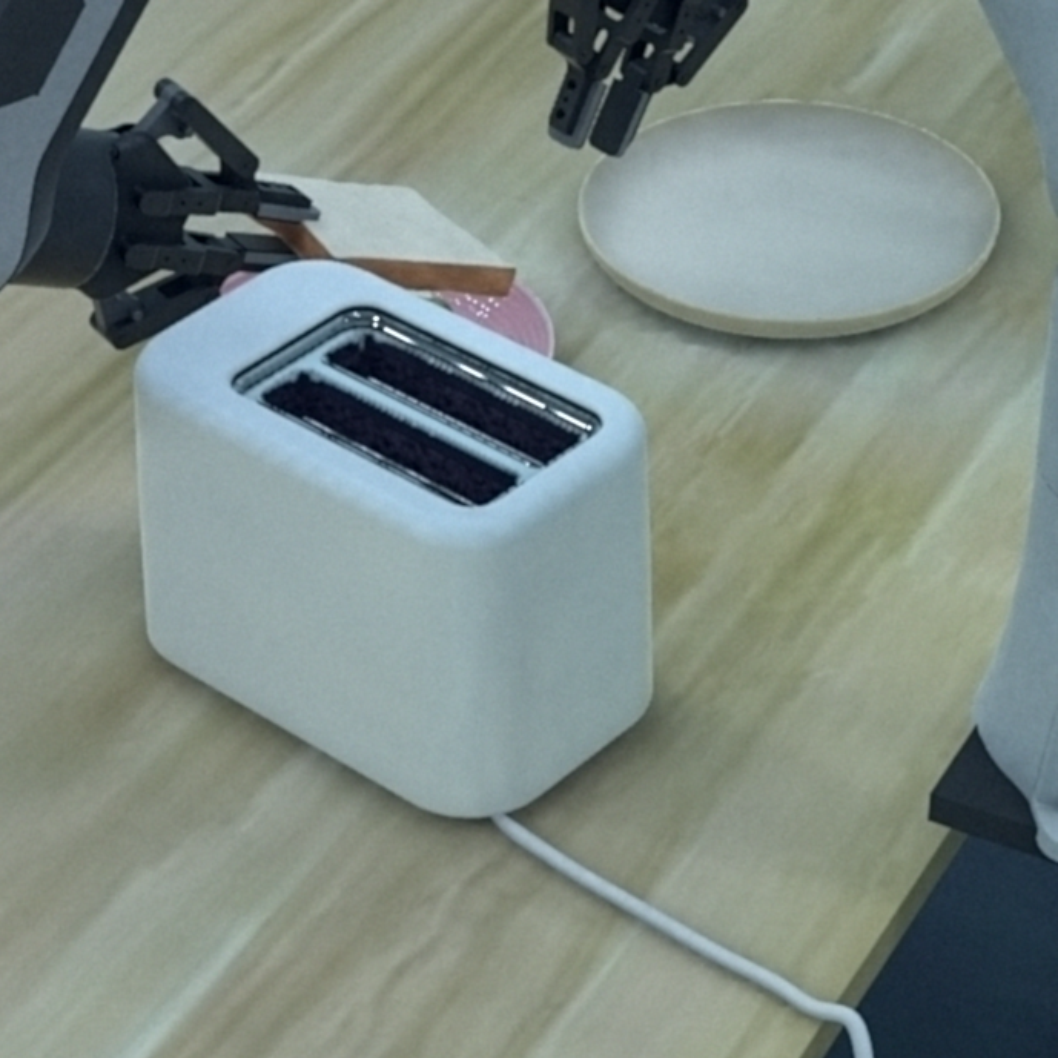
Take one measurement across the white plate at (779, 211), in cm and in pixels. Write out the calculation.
True size: about 22.6 cm
Edge pixels: (578, 218), (999, 218)
Size in pixels = 999 - 578 = 421 px
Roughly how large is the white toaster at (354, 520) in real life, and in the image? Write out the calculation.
True size: about 25.1 cm
Edge pixels: (135, 416), (652, 662)
Size in pixels = sqrt((652 - 135)^2 + (662 - 416)^2) = 573 px
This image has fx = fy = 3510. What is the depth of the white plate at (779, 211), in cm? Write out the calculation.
Depth = focal length * true size / size in pixels = 3510 * 22.6 / 421 = 188.4 cm
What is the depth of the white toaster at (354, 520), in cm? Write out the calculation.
Depth = focal length * true size / size in pixels = 3510 * 25.1 / 573 = 153.8 cm
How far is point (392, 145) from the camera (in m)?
1.991
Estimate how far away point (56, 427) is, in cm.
177.5
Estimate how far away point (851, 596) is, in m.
1.653
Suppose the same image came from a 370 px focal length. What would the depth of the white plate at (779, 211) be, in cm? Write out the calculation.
Depth = focal length * true size / size in pixels = 370 * 22.6 / 421 = 19.9 cm
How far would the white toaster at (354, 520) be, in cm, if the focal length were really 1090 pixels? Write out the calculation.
Depth = focal length * true size / size in pixels = 1090 * 25.1 / 573 = 47.7 cm
